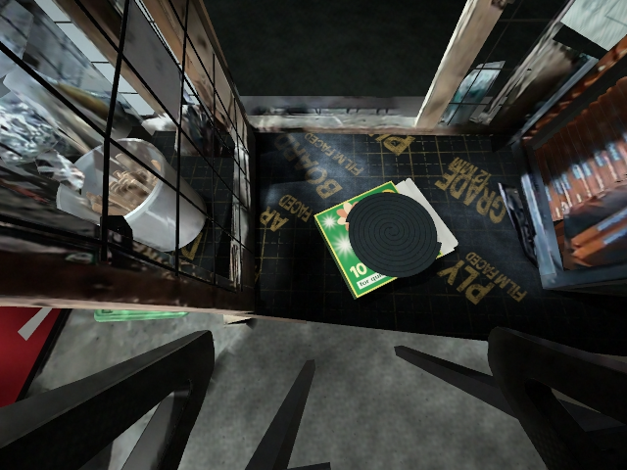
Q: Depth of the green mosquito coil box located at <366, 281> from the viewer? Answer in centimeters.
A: 31.0 centimeters
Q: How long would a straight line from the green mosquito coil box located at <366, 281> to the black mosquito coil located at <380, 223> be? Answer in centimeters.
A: 8.6 centimeters
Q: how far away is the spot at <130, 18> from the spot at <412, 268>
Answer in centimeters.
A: 34.7 centimeters
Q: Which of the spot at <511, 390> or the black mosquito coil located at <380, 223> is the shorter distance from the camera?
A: the spot at <511, 390>
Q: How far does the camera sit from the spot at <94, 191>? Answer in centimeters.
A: 32.5 centimeters
